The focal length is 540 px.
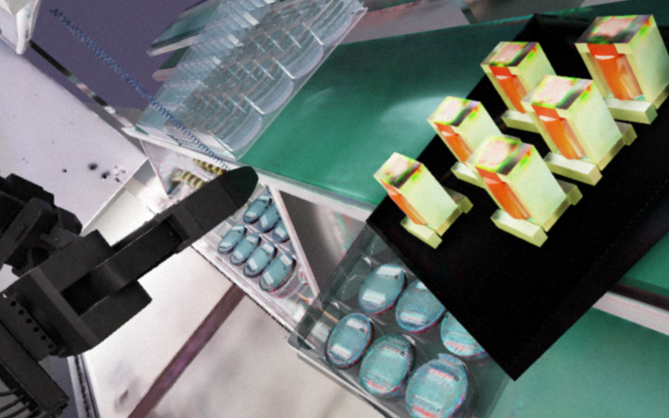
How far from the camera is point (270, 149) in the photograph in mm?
625

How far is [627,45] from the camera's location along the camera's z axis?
248 mm

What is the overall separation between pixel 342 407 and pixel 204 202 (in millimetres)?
442

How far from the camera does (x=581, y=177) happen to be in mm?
272

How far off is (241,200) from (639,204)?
24.3cm

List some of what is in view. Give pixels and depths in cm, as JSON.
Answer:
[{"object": "light blue disc", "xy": [376, 299], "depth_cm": 56.5}, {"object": "yellow transformer", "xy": [554, 112], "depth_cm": 25.6}]

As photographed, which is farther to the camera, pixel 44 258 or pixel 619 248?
pixel 44 258

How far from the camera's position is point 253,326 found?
96.1cm

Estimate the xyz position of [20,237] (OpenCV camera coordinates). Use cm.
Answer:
(-36.8, 3.3, 65.0)

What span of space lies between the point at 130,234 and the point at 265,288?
395 millimetres

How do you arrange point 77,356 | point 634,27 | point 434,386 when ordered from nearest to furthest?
point 634,27 → point 434,386 → point 77,356

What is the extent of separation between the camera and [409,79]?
50.5 centimetres

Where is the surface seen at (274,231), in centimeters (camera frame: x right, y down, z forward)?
(-9.0, 3.4, 81.6)

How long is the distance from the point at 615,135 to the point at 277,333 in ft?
2.35

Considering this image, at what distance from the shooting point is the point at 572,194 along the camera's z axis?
266mm

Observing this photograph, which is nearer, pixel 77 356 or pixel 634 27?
pixel 634 27

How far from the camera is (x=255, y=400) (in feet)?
2.71

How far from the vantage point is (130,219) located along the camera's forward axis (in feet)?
5.82
